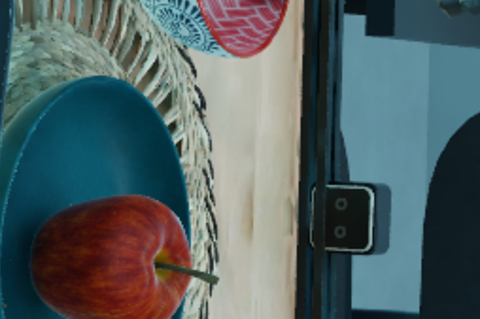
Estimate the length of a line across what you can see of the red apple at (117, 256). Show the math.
Real size ≈ 8.7 cm
Opposite edges: (30, 256), (190, 256)
Size in pixels = 190 - 30 = 160 px
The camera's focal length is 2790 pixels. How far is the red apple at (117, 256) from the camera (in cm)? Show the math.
Depth = focal length × real size / size in pixels = 2790 × 8.7 / 160 = 151.7 cm
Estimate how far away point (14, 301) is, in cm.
152.3
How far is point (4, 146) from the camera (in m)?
1.48
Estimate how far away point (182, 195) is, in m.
1.61
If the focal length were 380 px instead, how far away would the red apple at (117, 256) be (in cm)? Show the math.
Depth = focal length × real size / size in pixels = 380 × 8.7 / 160 = 20.7 cm
